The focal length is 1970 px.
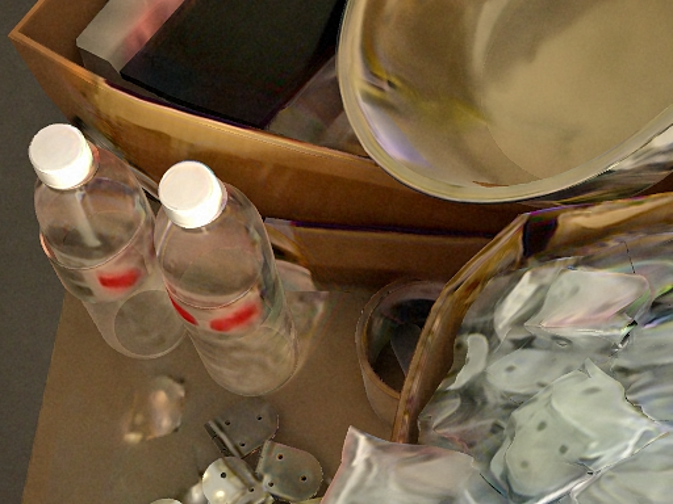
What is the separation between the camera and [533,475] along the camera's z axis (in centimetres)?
88.8

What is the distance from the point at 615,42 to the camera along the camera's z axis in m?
1.078

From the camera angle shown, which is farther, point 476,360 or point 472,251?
point 472,251

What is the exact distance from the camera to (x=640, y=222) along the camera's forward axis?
0.993m

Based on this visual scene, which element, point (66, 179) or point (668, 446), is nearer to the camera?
point (668, 446)

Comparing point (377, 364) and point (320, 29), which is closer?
point (320, 29)

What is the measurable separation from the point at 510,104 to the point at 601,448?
282mm

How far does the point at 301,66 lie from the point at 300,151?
72mm

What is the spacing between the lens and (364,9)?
1094 mm

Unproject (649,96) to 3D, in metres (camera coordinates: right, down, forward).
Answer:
(0.167, -0.083, 1.051)

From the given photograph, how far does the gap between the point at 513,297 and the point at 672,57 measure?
0.182 meters

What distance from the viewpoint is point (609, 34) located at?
1083mm

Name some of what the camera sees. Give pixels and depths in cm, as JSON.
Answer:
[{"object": "clear plastic bottle", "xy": [259, 332], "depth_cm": 113.7}, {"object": "filled plastic bag", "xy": [584, 316], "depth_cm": 92.9}]

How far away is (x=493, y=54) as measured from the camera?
111.6cm

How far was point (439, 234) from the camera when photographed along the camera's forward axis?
112.3 centimetres

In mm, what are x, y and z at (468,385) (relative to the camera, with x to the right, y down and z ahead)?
(63, 64, 944)

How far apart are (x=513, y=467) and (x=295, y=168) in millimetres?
251

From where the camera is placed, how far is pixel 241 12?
43.88 inches
